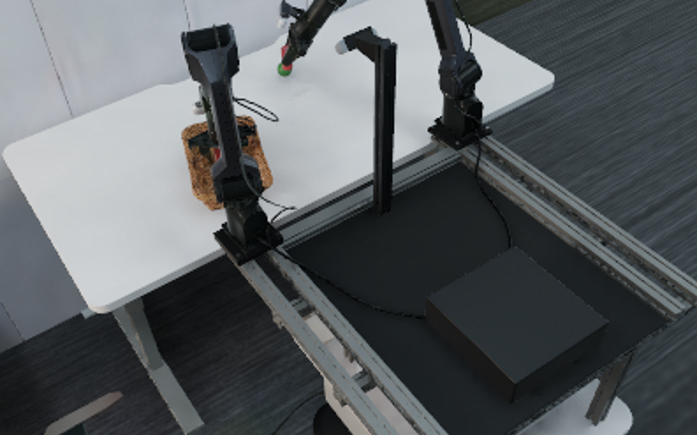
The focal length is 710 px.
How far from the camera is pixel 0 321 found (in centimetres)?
223.2

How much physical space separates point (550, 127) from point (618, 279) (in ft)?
5.685

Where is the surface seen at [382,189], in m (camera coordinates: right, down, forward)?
(0.073, -0.060, 1.575)

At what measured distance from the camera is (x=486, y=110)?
1.962 meters

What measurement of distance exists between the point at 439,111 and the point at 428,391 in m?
0.896

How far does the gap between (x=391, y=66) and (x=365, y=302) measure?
465mm

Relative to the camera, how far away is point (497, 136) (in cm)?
308.1

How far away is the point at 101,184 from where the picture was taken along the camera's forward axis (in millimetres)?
1782

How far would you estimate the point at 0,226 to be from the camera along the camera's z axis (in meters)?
2.037

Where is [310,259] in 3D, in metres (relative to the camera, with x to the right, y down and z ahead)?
(-0.084, 0.092, 1.541)

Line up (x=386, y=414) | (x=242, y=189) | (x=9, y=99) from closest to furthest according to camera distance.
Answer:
1. (x=242, y=189)
2. (x=386, y=414)
3. (x=9, y=99)

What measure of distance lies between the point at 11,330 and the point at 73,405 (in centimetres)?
35.2

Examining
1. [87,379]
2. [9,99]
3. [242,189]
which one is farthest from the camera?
[87,379]

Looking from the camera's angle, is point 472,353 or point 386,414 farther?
point 386,414

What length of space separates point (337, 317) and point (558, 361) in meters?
0.415

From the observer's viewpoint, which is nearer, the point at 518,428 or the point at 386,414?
the point at 518,428

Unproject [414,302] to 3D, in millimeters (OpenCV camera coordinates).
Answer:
(132, 172, 1454)

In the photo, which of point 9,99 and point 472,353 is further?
point 9,99

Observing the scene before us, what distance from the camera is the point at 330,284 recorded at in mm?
1491

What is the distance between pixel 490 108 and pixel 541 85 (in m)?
0.180

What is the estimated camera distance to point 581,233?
5.087 feet

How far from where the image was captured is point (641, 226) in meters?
2.689

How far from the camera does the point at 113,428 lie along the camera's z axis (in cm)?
211.0
